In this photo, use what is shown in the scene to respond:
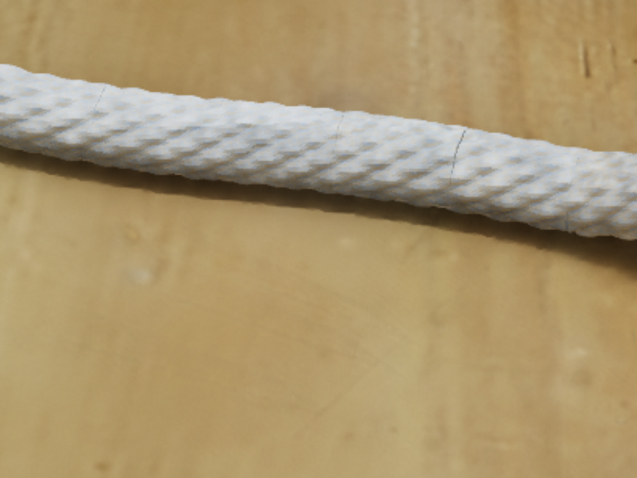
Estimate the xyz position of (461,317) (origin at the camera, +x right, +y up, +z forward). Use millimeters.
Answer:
(28, -16, 517)

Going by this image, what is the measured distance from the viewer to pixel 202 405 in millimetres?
500

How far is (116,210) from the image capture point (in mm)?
543

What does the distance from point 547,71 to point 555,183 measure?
0.057 m

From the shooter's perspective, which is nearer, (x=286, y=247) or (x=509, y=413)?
(x=509, y=413)

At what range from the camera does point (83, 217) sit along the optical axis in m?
0.541

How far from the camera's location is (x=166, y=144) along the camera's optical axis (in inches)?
21.32

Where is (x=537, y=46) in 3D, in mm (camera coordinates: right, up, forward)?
(49, 43, 583)

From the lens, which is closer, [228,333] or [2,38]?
[228,333]

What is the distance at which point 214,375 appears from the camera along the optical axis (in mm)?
506

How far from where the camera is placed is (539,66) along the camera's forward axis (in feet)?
1.894

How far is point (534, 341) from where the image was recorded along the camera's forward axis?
1.679 feet

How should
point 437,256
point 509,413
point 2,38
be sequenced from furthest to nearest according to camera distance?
1. point 2,38
2. point 437,256
3. point 509,413

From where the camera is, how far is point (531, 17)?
59.1 cm

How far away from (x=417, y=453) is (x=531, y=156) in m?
0.073

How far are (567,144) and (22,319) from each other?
0.123m

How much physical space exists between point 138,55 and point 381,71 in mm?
54
